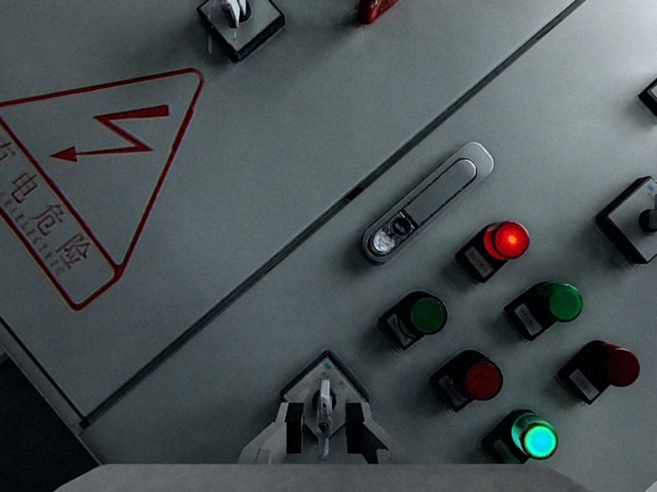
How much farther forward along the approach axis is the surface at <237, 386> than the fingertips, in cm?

~2.6 cm

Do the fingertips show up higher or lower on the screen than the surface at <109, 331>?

lower

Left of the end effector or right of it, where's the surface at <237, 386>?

left

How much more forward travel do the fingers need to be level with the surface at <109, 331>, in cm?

~2.6 cm

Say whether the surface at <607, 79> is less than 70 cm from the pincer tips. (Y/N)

Y

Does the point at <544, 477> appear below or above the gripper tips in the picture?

below

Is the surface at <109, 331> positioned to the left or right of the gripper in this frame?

left

